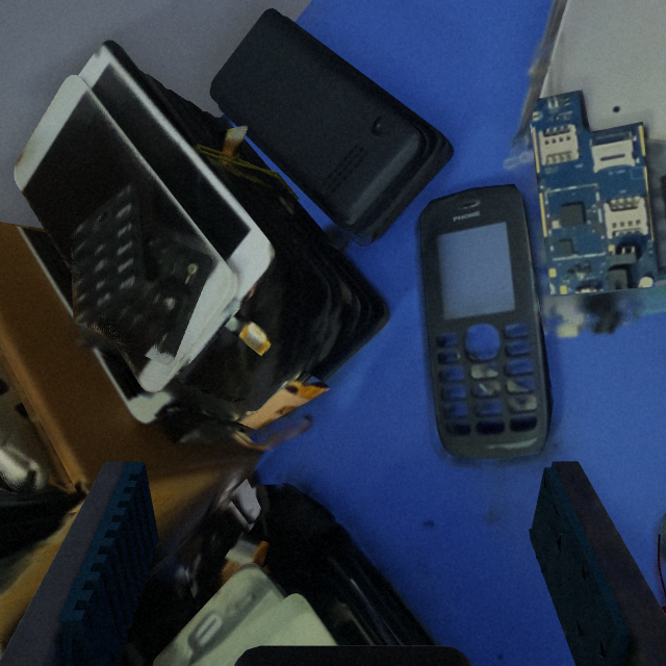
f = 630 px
Pick the nearer of the phone component @ column 112, row 227 and point column 25, row 529.
=> point column 25, row 529
Pick the nearer of the blue circuit board @ column 582, row 209 and point column 327, row 146.
=> the blue circuit board @ column 582, row 209
Pick the nearer of point column 146, row 405 and point column 612, row 578.
=> point column 612, row 578
Pick the nearer of point column 527, row 362 and point column 584, row 517.
=> point column 584, row 517
the depth at point column 20, row 542?
=> 7.4in
how far between the blue circuit board @ column 582, row 209 and the phone component @ column 112, row 227
=> 6.6in
